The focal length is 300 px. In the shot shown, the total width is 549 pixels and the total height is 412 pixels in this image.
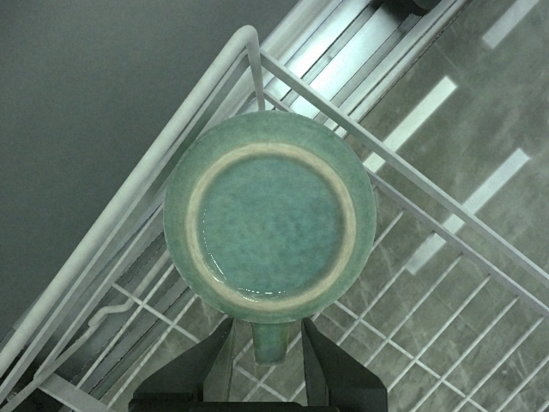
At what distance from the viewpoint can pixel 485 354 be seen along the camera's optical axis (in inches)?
10.90

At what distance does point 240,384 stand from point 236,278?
199 mm

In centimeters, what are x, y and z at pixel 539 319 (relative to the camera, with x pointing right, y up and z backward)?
(19.4, -8.3, -22.2)

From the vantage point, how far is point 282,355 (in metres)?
0.162

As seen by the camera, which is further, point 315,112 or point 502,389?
point 502,389

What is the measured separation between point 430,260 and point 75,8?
14.13 inches

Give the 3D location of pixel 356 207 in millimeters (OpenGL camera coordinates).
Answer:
(34, -1, -126)

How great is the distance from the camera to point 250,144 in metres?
0.121

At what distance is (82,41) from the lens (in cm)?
24.2

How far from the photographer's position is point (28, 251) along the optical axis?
0.857 ft

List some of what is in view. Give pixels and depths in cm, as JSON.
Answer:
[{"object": "white wire dish rack", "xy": [106, 219], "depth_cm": 11.4}, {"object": "green cup", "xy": [298, 233], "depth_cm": 13.0}]

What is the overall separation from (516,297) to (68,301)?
0.288m

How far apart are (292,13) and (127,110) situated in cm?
15.4

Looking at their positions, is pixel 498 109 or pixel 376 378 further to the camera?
pixel 498 109

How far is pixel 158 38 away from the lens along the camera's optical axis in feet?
0.793

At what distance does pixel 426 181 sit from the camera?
5.73 inches

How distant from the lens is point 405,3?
22.0 cm

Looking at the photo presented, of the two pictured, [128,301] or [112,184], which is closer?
[128,301]
